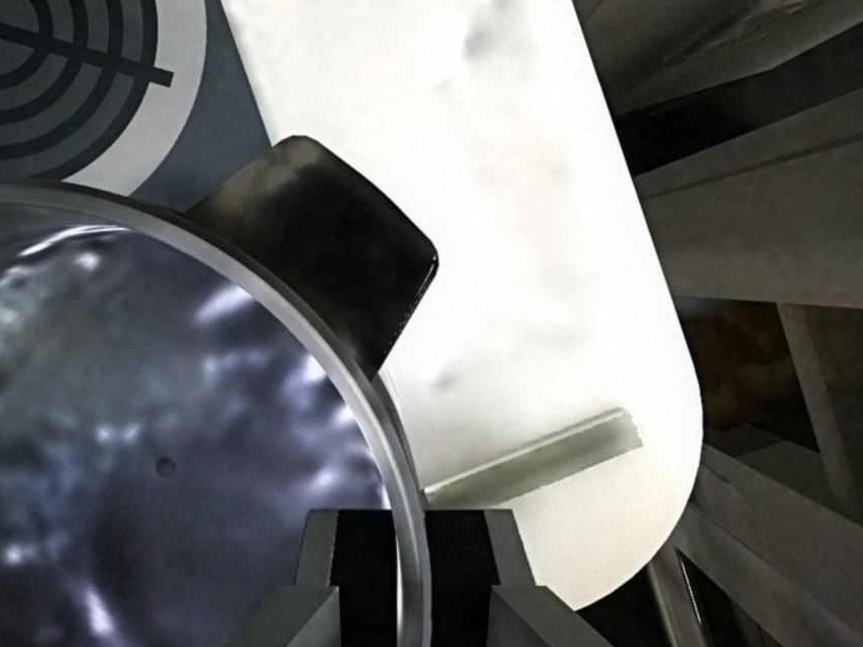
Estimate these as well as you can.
Input: The small flat bar located at [572, 447] left of the gripper? Answer in JSON.
Output: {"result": false}
Input: How much farther forward along the approach axis is the small flat bar located at [572, 447] than the fingertips (millimeters)? Answer in JSON.
Output: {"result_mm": 49}
